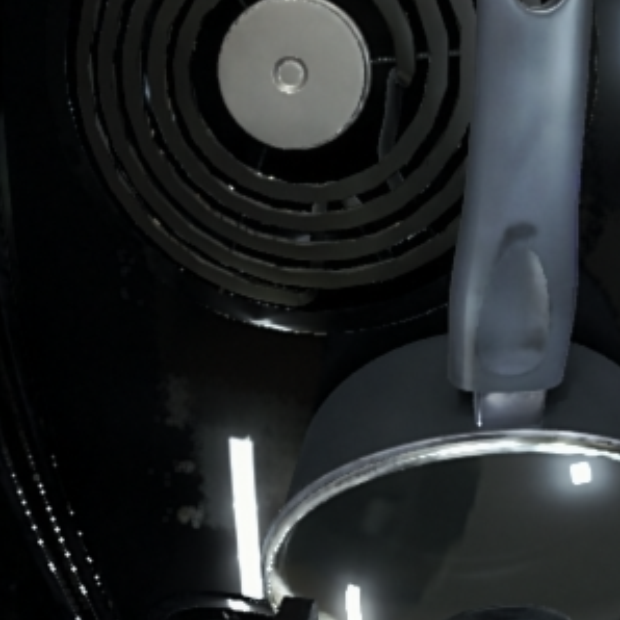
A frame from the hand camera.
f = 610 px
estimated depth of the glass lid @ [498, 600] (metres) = 0.199
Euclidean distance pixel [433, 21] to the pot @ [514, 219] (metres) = 0.091
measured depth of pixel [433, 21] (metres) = 0.193
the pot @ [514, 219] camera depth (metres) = 0.146
